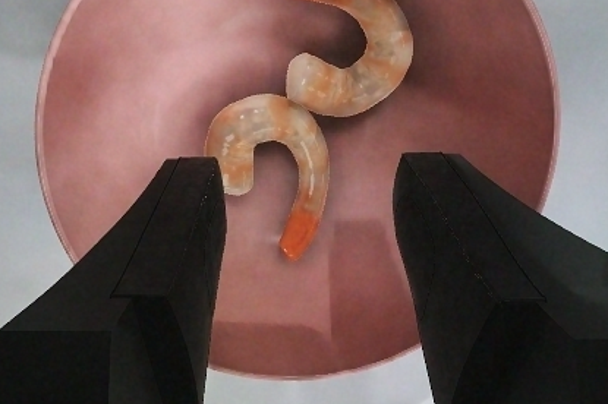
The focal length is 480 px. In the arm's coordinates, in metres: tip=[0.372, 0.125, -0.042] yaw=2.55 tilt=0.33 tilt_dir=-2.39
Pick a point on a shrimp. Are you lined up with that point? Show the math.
Shrimp: at (287, 123)
Where the gripper would land: (292, 150)
Offset right in the image ≈ -0.002 m
Offset up in the image ≈ 0.011 m
Image right, in the arm's axes = (cos(yaw), sin(yaw)) = (cos(2.55), sin(2.55)) = (-0.830, 0.558)
Image up, in the arm's axes = (-sin(yaw), cos(yaw)) = (-0.558, -0.830)
Move = offset right * image right + offset up * image up = -0.002 * (-0.830, 0.558) + 0.011 * (-0.558, -0.830) = (-0.004, -0.010) m
Target = tip + move = (0.372, 0.125) + (-0.004, -0.010) = (0.368, 0.115) m
Length of the move = sqrt((-0.004)^2 + (-0.010)^2) = 0.011 m
Lined up (within 0.02 m)? 0.011 < 0.02, so yes
